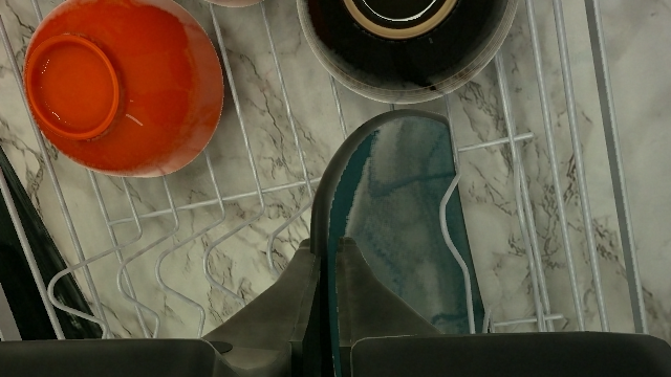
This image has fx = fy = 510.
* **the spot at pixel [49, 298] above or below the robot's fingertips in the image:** below
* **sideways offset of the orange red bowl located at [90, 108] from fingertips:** left 5 in
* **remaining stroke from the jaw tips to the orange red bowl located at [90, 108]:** 5 in
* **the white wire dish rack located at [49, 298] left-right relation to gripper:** left
